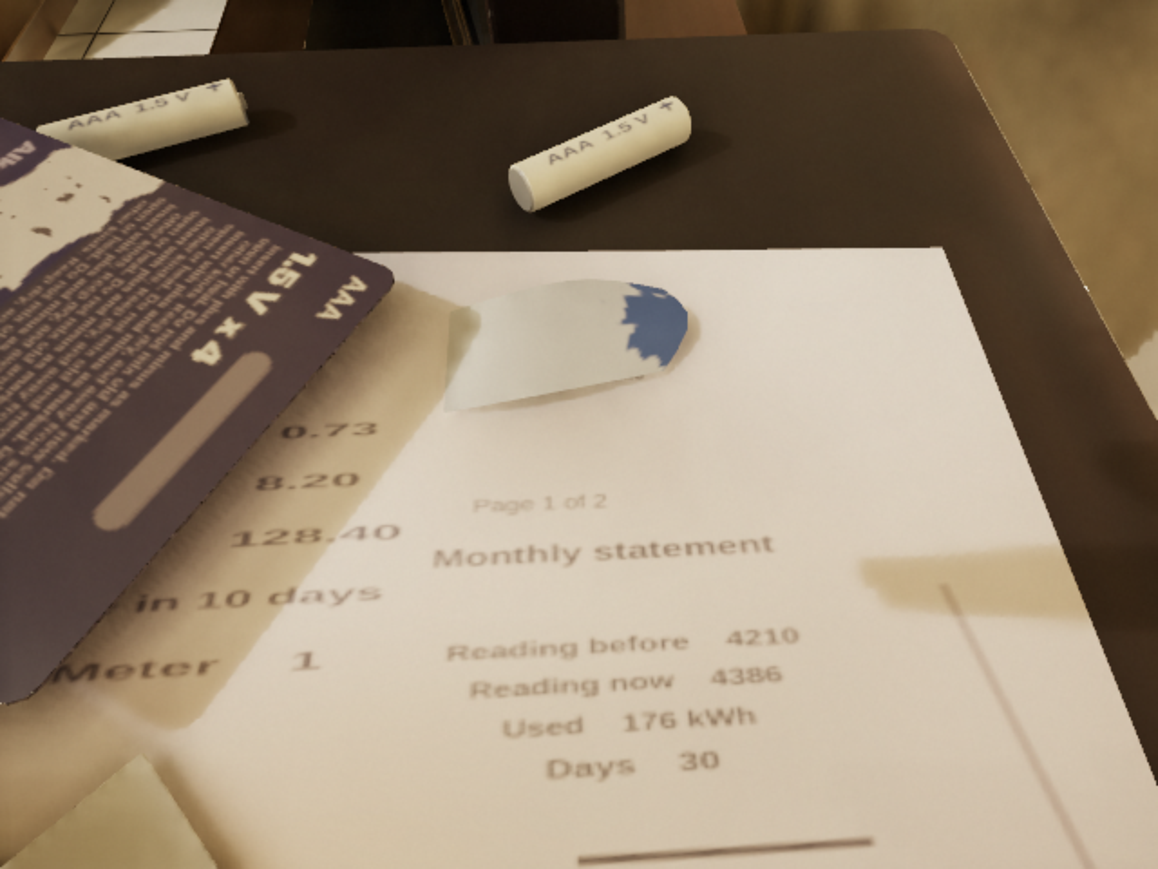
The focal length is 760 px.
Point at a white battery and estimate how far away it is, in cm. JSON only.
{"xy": [588, 160], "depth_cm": 16.4}
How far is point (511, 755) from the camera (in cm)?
10.5
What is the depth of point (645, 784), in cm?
10.3
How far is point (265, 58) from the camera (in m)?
0.201
